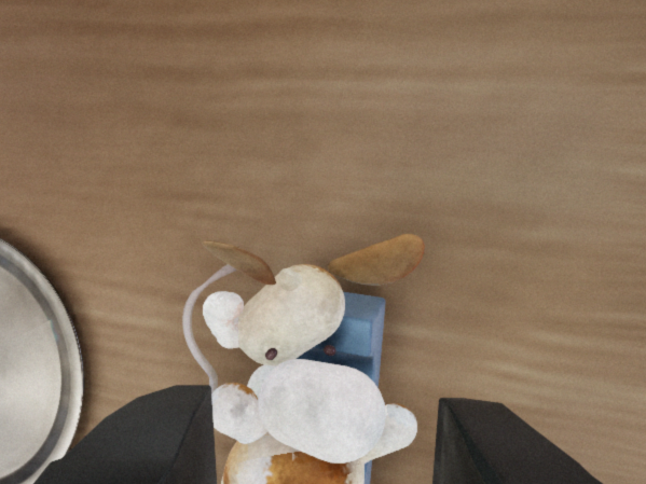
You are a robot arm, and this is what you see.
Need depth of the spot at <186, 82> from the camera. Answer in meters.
The spot at <186, 82> sits about 0.184 m away.

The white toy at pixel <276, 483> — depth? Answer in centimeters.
Close to 13.3 cm.

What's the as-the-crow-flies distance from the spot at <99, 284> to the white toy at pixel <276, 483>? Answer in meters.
That's roughly 0.096 m.

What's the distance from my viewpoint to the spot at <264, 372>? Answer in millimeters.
Around 141 mm.

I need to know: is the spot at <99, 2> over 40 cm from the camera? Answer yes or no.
No

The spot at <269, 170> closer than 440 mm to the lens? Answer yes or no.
Yes

